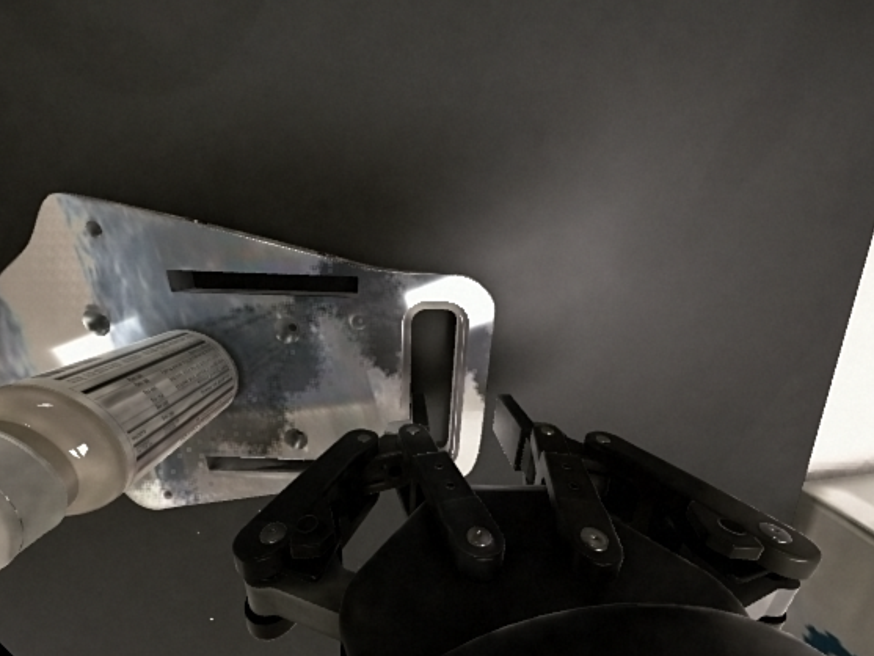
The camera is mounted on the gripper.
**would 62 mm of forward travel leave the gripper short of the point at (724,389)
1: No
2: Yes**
1

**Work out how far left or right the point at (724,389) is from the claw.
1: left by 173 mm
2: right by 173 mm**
2

